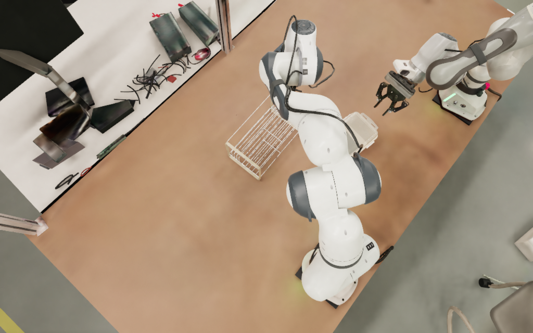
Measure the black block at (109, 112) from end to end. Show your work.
Real size ≈ 18.2 cm
Opposite edges: (92, 125), (126, 100)
Apparent size = √((126 − 92)² + (125 − 100)²) = 42 px
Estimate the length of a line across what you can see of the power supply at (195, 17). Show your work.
Real size ≈ 23.8 cm
Opposite edges: (184, 4), (215, 40)
Apparent size = √((215 − 184)² + (40 − 4)²) = 48 px
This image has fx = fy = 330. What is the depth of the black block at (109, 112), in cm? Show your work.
Distance = focal length × real size ÷ apparent size = 330 × 18.2 ÷ 42 = 143.0 cm
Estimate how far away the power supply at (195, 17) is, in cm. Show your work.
Distance = focal length × real size ÷ apparent size = 330 × 23.8 ÷ 48 = 163.6 cm
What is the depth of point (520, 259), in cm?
208.3
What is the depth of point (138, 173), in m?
1.421
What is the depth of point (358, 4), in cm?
175.3
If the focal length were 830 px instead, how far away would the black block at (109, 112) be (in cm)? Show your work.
Distance = focal length × real size ÷ apparent size = 830 × 18.2 ÷ 42 = 359.7 cm
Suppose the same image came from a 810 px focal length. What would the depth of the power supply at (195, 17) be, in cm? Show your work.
Distance = focal length × real size ÷ apparent size = 810 × 23.8 ÷ 48 = 401.6 cm
